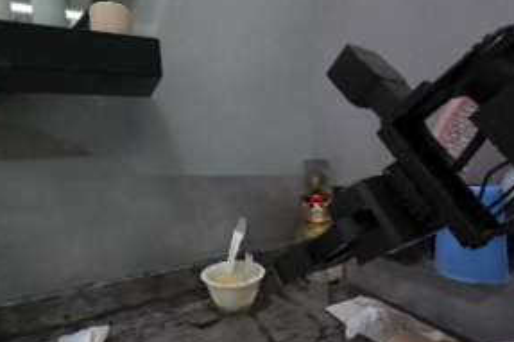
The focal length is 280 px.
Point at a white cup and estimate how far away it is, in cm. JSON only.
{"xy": [231, 301], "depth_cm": 44.6}
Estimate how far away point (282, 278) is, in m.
0.283
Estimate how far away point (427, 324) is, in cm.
41.0
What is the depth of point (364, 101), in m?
0.222
